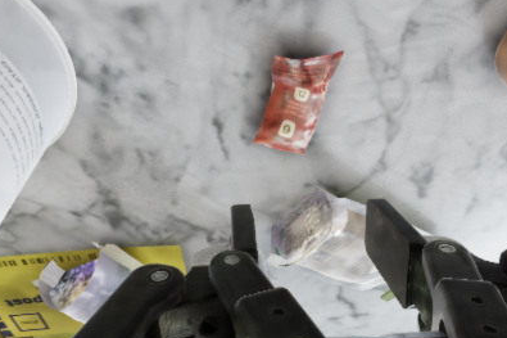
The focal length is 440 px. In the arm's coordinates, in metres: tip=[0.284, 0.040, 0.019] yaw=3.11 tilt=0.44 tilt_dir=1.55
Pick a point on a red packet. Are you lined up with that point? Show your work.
Red packet: at (295, 93)
Going straight down, the gripper lands at: (282, 111)
Error right in the image ≈ 0.006 m
Error up in the image ≈ 0.012 m
Image right, in the arm's axes = (cos(yaw), sin(yaw)) = (cos(3.11), sin(3.11)) = (-1.000, 0.032)
Image up, in the arm's axes = (-sin(yaw), cos(yaw)) = (-0.032, -1.000)
Move = error right × image right + error up × image up = 0.006 × (-1.000, 0.032) + 0.012 × (-0.032, -1.000) = (-0.006, -0.012) m
Target = tip + move = (0.284, 0.040) + (-0.006, -0.012) = (0.278, 0.028) m
Length of the move = √((-0.006)² + (-0.012)²) = 0.013 m
Lined up (within 0.02 m)? 0.013 < 0.02, so yes
